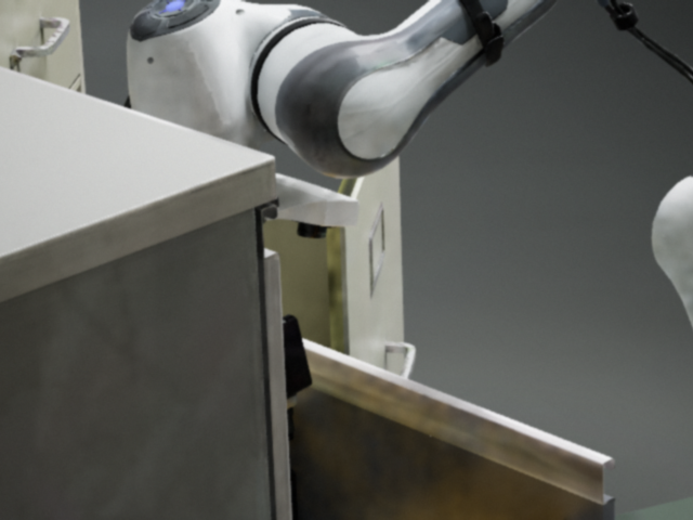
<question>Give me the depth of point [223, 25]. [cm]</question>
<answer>206 cm</answer>
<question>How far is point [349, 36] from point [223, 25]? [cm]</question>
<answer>9 cm</answer>
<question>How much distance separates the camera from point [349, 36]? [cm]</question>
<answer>206 cm</answer>
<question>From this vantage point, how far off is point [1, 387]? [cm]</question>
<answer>169 cm</answer>
